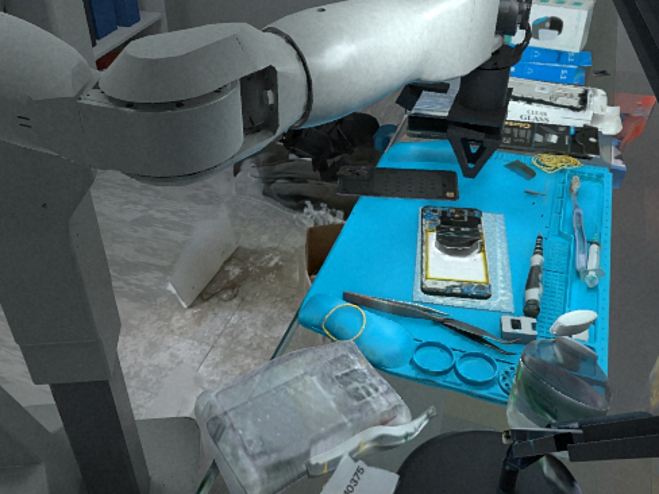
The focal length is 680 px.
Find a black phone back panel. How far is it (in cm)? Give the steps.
Position in the image: (440, 184)
Edges: (337, 179), (459, 186)
Apparent size = sqrt((459 - 337)^2 + (186 - 179)^2) = 122 px
Actual size: about 16.8 cm
Depth = focal length * actual size / apparent size = 680 * 16.8 / 122 = 93.6 cm
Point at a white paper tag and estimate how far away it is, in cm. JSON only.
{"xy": [346, 483], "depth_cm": 57.1}
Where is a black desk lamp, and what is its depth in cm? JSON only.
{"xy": [458, 489], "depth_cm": 54.0}
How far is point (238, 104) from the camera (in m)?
0.546
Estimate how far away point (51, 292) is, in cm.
118.7
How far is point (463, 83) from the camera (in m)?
0.825
